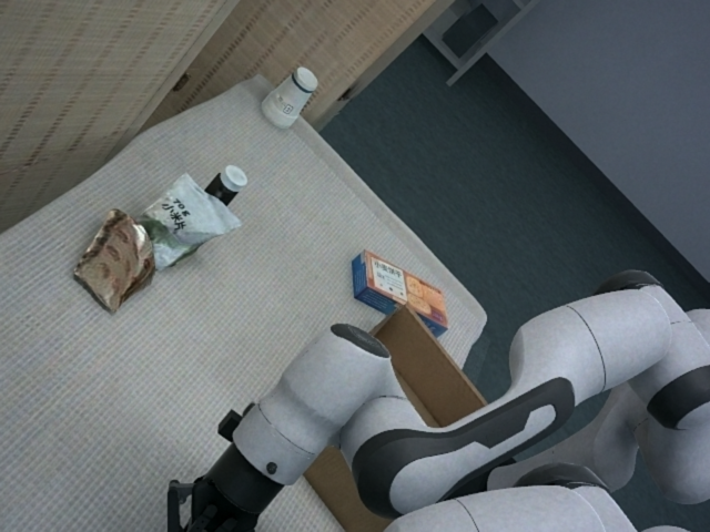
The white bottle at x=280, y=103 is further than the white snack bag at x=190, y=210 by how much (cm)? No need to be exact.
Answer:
44 centimeters.
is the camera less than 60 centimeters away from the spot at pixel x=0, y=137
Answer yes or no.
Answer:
No.
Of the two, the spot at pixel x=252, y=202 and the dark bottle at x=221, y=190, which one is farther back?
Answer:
The spot at pixel x=252, y=202.
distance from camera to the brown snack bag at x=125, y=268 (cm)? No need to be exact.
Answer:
130 centimeters.
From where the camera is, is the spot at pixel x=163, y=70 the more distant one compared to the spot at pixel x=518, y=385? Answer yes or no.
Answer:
Yes.
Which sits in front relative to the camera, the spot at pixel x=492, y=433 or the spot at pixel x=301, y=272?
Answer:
The spot at pixel x=492, y=433.
